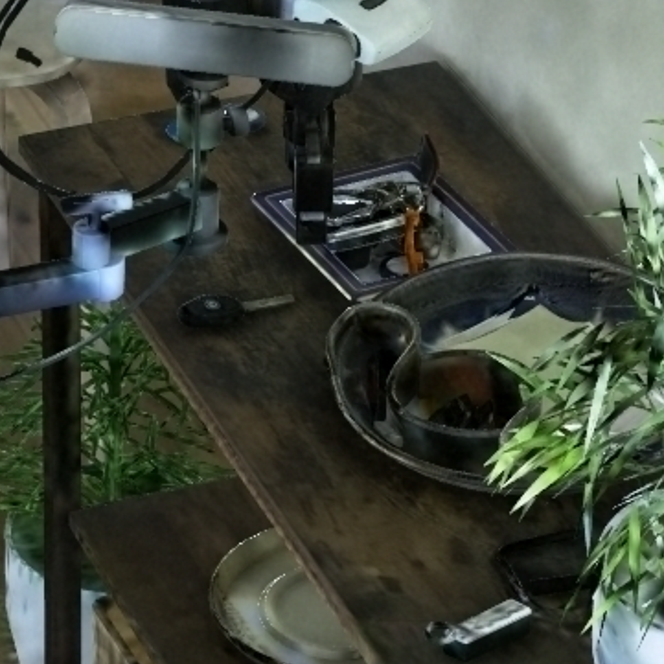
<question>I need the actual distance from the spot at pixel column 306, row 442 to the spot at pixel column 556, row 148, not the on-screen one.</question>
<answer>0.43 m</answer>
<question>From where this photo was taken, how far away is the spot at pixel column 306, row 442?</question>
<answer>2.72 m</answer>
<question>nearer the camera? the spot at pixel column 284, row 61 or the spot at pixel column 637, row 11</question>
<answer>the spot at pixel column 284, row 61</answer>
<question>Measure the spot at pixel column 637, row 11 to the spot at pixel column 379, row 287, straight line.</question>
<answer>0.27 m</answer>
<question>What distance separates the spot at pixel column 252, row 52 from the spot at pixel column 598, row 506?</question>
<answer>0.52 m</answer>
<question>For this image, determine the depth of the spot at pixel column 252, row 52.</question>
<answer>2.29 m</answer>
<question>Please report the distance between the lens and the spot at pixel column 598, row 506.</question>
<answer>2.67 m</answer>
